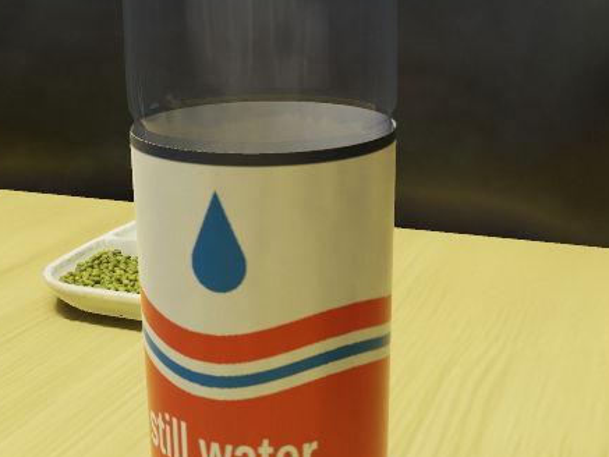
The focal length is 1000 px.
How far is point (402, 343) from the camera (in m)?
0.50
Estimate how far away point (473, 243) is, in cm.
66.4
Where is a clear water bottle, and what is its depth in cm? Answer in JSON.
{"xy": [297, 27], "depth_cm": 19.7}
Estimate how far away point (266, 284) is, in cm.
21.4
